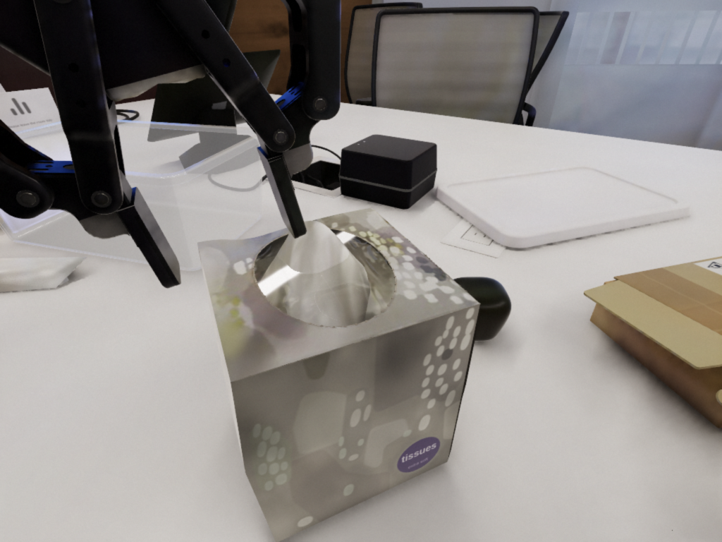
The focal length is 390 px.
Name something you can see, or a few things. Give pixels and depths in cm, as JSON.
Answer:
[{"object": "white flat board", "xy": [627, 205], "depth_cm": 55.9}, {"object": "tissue box", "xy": [376, 400], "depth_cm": 18.4}]

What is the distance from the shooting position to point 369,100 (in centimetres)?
162.6

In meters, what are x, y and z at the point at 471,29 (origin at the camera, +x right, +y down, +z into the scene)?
(0.347, -0.760, 1.242)

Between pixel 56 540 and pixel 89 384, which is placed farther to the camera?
pixel 89 384

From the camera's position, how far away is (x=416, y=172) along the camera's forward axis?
1.872 ft

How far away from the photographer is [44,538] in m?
0.218

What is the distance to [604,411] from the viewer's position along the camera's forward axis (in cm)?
28.4

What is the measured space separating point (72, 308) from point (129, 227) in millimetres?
328

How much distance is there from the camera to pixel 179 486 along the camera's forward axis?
9.52 inches

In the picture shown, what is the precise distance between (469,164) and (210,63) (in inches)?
27.59

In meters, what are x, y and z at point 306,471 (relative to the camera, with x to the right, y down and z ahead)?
(-0.026, 0.096, 0.190)

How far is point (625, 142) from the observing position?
0.882m

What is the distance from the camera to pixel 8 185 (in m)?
0.120

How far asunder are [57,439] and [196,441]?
9.6 centimetres

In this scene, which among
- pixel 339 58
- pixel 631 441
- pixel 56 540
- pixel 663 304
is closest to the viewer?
pixel 339 58

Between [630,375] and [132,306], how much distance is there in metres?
0.452

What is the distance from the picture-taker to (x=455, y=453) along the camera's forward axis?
10.16 inches

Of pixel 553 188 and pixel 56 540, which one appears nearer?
pixel 56 540
